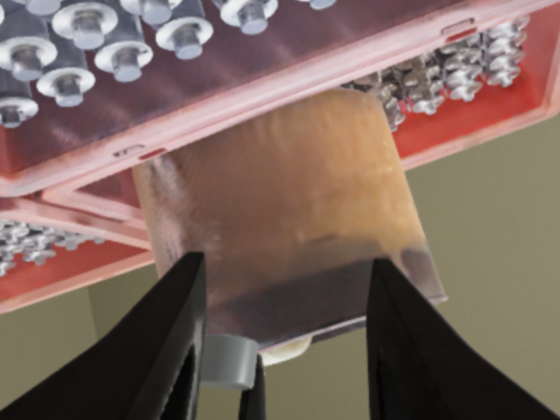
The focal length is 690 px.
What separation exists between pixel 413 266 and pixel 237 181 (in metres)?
0.14

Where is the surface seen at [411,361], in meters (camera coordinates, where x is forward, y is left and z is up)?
(0.084, -0.016, -0.018)

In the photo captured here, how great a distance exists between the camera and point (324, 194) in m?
0.46

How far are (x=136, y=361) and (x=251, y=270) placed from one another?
0.38m

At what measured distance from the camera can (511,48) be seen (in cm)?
55.7

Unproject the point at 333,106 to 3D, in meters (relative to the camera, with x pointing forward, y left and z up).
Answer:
(0.488, -0.038, 0.074)

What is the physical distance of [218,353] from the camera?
6.58 inches

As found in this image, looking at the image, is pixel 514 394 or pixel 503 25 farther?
pixel 503 25

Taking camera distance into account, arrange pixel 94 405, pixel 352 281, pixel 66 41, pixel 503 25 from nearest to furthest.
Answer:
pixel 94 405, pixel 66 41, pixel 352 281, pixel 503 25

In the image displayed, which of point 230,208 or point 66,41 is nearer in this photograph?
point 66,41

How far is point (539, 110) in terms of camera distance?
0.66 meters

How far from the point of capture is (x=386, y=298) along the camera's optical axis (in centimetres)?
10.0

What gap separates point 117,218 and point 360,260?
218 mm

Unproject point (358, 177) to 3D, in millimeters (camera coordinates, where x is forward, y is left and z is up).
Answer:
(479, -55, 23)

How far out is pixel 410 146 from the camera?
2.246 ft

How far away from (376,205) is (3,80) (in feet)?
0.83

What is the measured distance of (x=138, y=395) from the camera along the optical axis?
0.07 m

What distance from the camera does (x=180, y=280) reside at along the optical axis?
10.1cm

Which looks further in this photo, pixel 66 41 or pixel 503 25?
pixel 503 25

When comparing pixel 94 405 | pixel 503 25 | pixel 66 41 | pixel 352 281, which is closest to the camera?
pixel 94 405

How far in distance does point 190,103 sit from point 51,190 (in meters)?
0.12

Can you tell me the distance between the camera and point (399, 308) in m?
0.09

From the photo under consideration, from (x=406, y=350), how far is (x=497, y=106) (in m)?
0.62
